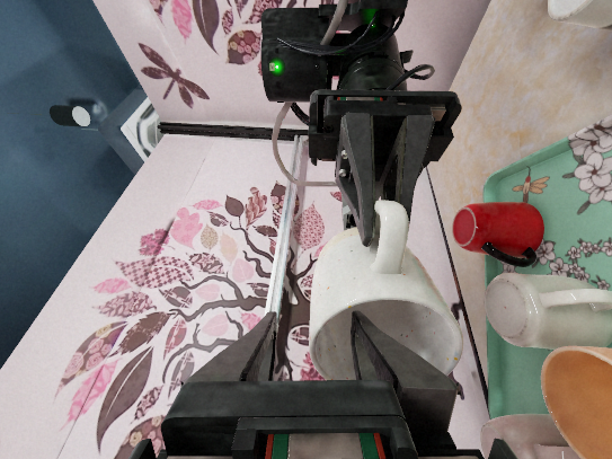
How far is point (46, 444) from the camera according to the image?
0.431 meters

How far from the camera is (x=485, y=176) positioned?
0.465 meters

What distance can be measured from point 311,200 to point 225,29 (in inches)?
20.07

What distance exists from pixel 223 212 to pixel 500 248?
2.123 ft

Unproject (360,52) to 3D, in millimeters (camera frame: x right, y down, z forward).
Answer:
(45, -148, 197)

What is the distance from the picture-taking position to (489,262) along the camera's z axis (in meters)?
0.420

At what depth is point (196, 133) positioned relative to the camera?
2.899ft

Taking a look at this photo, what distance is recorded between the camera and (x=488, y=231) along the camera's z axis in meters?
0.342

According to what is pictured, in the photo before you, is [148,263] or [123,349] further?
[148,263]

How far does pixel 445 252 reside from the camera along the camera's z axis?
2.084 feet

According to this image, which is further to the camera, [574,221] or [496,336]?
[496,336]

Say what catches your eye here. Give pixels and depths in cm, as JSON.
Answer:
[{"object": "red mug", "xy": [471, 228], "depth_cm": 36.2}, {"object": "white mug", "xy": [559, 323], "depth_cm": 24.8}]

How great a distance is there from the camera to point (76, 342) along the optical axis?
52.0 centimetres

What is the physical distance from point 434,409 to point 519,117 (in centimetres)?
50.3

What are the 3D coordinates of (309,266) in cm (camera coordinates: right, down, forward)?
(0.9, 9.8, 62.8)

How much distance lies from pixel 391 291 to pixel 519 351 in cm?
40.1

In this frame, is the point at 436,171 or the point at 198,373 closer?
the point at 198,373

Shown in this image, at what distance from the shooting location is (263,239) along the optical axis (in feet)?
2.184
